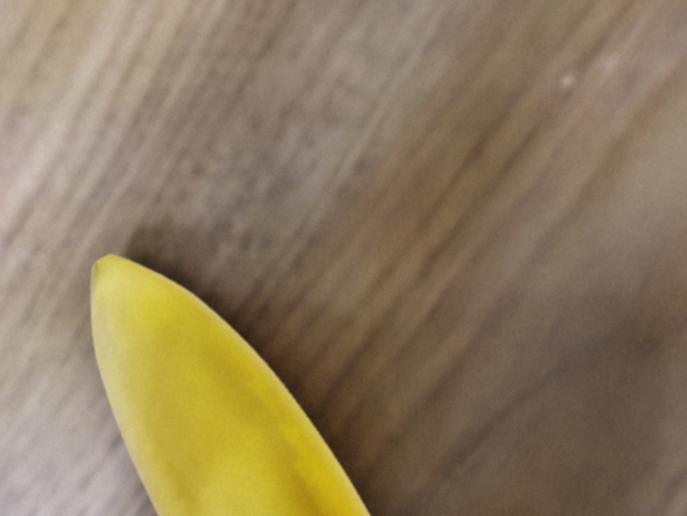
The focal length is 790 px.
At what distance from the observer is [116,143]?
0.165 metres

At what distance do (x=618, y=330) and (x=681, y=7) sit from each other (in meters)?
0.068

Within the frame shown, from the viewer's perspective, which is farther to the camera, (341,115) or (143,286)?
(341,115)

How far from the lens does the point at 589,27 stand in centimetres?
16.6

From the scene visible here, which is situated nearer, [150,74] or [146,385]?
[146,385]

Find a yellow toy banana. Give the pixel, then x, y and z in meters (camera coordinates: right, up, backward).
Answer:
(217,427), at (-0.021, -0.028, -0.132)

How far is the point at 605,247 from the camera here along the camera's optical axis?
0.163 meters

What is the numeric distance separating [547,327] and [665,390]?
0.027 m

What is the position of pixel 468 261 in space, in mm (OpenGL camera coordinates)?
(26, -1, -163)

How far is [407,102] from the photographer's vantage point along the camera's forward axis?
165 mm

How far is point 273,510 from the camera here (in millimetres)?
129

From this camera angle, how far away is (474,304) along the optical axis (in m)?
0.163

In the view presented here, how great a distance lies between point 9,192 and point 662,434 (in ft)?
0.471

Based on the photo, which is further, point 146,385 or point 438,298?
point 438,298

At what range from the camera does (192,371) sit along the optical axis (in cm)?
13.5

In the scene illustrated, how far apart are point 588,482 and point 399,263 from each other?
0.058 meters

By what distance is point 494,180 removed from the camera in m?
0.164

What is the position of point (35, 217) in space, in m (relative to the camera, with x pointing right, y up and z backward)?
(-0.065, 0.008, -0.164)
